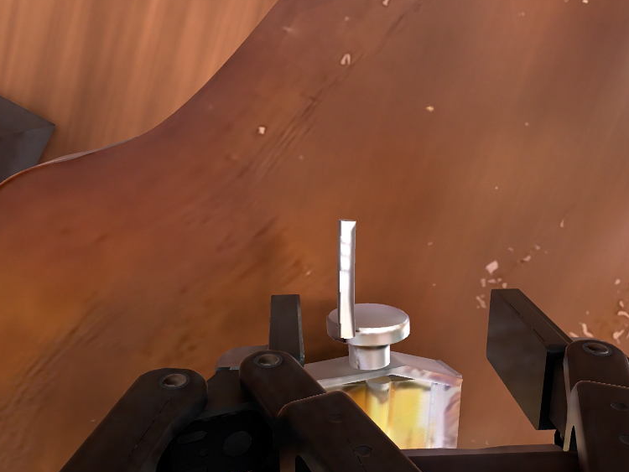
pixel (321, 450) z distance from camera: 87 mm
pixel (362, 453) camera depth: 86 mm
depth reading for pixel (185, 403): 108 mm
pixel (518, 325) depth estimate: 147 mm
pixel (354, 426) or pixel (497, 297) nearer camera: Pixel (354, 426)
pixel (329, 417) distance from lens: 94 mm
